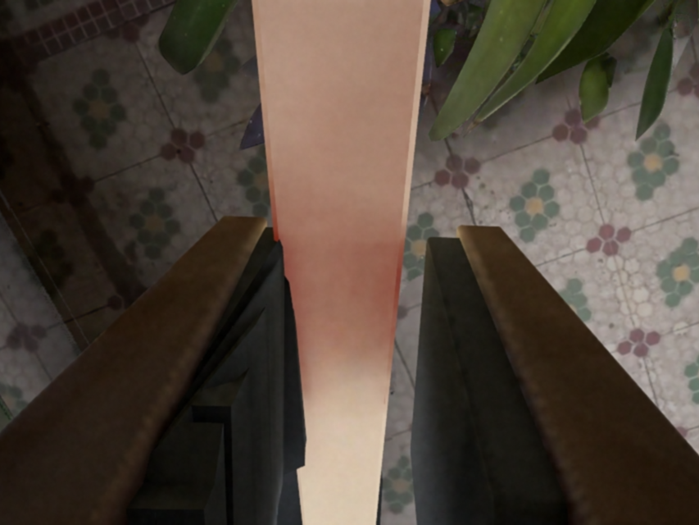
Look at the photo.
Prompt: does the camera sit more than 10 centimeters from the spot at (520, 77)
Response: Yes

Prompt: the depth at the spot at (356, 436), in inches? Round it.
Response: 3 inches

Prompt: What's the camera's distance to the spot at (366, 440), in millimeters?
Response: 78 millimeters

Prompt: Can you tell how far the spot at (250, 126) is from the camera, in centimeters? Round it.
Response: 48 centimeters

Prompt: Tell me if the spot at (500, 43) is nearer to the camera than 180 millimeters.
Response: No

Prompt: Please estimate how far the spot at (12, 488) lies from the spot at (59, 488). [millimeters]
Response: 2 millimeters

